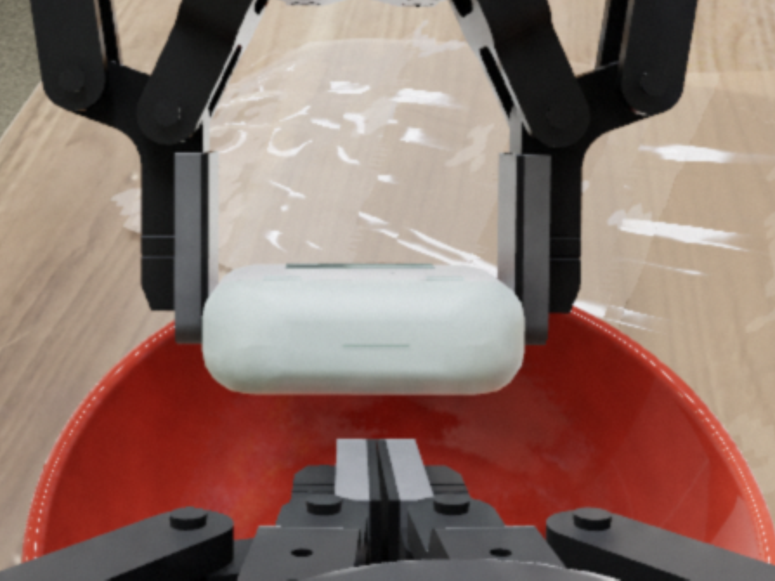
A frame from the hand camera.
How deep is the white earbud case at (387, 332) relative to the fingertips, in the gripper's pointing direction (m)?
0.007 m.

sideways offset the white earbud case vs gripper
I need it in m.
0.002 m right.

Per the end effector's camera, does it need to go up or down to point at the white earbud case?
Up.

